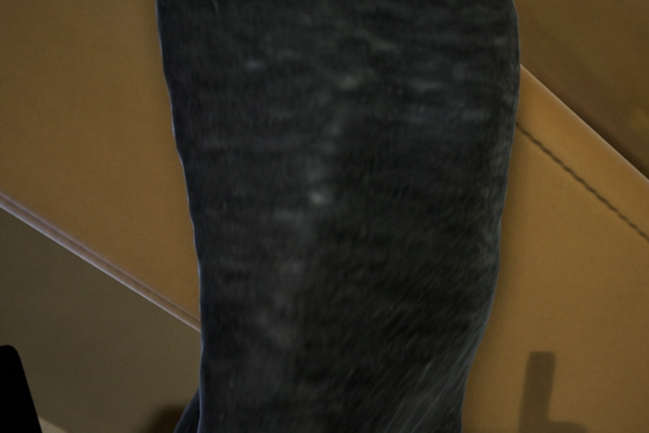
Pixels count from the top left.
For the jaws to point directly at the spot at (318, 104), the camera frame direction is up.
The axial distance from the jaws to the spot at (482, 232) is 0.030 m.
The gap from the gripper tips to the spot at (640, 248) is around 0.083 m.
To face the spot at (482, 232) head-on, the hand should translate 0.024 m to the right and 0.004 m up.
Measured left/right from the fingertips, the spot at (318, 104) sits 0.006 m to the left.
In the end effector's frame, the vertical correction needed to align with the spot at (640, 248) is 0.010 m down.
